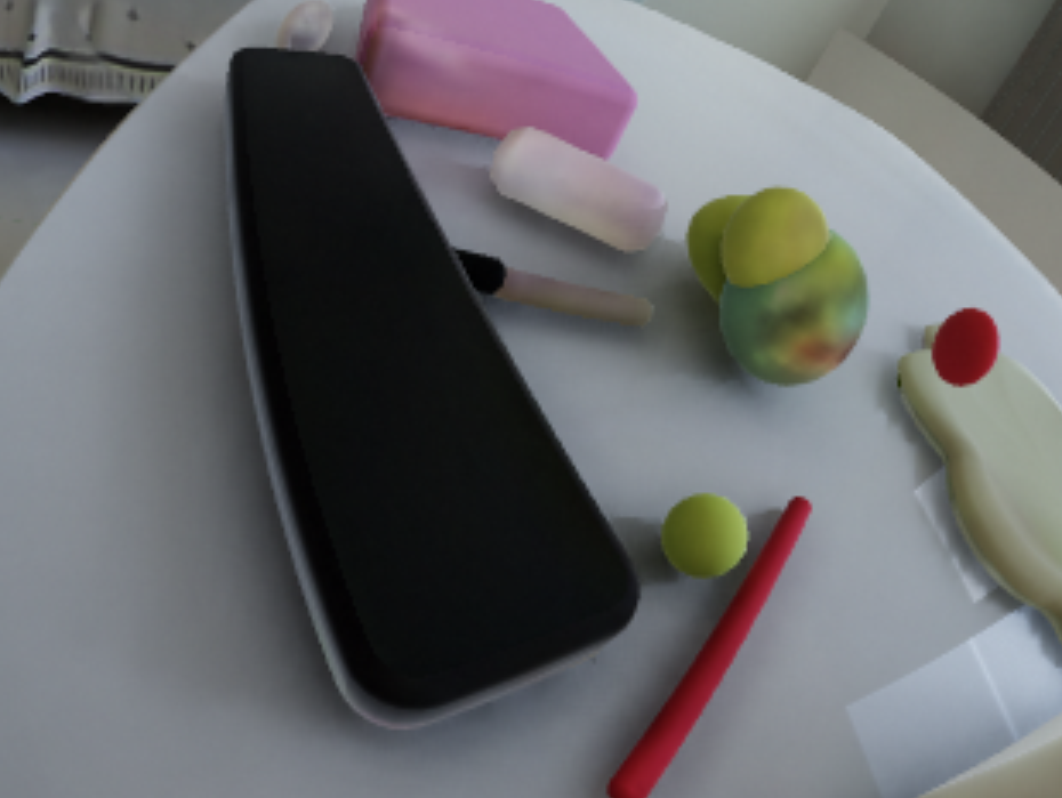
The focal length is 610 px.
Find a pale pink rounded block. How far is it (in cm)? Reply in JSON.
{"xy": [546, 159], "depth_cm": 14.9}
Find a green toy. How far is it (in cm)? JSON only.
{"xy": [779, 303], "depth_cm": 12.5}
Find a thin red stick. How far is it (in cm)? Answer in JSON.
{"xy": [649, 762], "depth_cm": 6.3}
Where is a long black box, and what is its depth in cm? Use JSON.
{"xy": [381, 361], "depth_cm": 7.9}
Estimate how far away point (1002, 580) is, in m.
0.13
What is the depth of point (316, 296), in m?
0.08
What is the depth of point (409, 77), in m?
0.16
